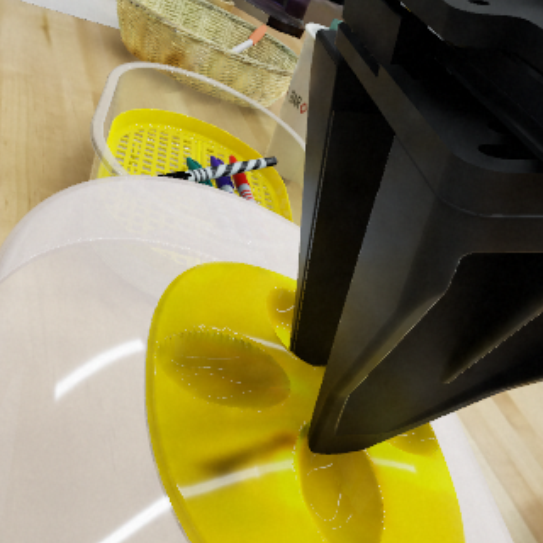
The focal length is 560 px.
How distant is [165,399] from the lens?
0.365 feet

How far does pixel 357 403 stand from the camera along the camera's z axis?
0.113 meters

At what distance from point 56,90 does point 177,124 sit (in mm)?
115

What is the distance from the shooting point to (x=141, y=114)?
501mm

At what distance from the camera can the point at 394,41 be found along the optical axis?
83 millimetres

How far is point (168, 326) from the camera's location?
0.128m

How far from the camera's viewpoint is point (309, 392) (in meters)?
0.132

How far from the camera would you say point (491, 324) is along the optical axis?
3.72 inches

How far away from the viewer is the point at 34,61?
1.827 ft

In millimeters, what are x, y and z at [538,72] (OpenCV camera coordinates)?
(27, -20, 61)

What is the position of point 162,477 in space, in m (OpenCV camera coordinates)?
(-0.020, 0.039, 0.099)

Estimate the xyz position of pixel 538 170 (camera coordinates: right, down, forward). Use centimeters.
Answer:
(2.8, -1.0, 6.1)

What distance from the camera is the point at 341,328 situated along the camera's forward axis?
100 mm
